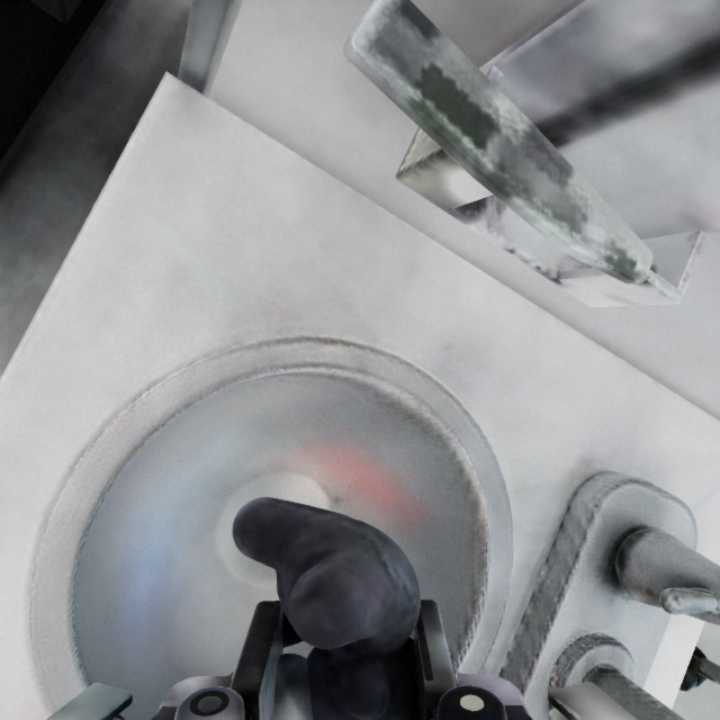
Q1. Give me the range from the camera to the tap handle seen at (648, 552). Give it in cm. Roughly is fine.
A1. 22

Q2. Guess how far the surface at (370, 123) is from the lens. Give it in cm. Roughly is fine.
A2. 16

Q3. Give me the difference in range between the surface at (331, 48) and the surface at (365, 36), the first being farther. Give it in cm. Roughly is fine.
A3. 4

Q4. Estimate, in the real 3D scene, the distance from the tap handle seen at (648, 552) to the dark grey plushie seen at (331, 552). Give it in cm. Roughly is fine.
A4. 15

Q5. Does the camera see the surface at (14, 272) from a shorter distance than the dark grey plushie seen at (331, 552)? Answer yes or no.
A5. No

